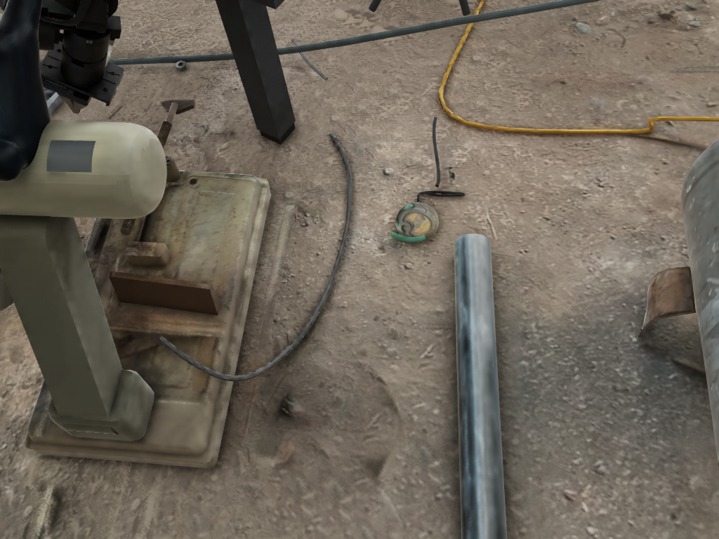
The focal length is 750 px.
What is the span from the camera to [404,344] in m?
0.99

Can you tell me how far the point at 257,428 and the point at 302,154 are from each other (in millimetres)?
450

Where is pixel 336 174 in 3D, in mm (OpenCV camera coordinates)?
(-35, -147, 1156)

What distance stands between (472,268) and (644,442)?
29.9cm

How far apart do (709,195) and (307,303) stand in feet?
1.72

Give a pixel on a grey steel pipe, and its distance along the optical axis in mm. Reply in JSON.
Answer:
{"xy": [484, 421], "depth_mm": 879}

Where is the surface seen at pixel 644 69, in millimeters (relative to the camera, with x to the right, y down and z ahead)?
(459, -321, 1202)

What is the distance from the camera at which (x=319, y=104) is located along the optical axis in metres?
1.23

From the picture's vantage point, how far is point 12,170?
2.200 feet

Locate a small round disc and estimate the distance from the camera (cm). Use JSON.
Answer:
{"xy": [413, 220], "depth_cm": 107.5}

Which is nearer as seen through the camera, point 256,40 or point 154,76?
point 256,40

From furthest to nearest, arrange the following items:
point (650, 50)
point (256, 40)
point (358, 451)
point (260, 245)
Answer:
point (650, 50) > point (260, 245) > point (256, 40) > point (358, 451)

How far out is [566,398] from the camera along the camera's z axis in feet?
3.06

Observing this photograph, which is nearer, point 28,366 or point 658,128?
point 28,366

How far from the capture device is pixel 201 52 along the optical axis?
1328 millimetres

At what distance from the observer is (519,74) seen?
1.22 m

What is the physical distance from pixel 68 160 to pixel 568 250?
0.67m

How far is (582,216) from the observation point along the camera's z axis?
3.513 feet

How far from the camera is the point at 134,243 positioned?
3.332ft
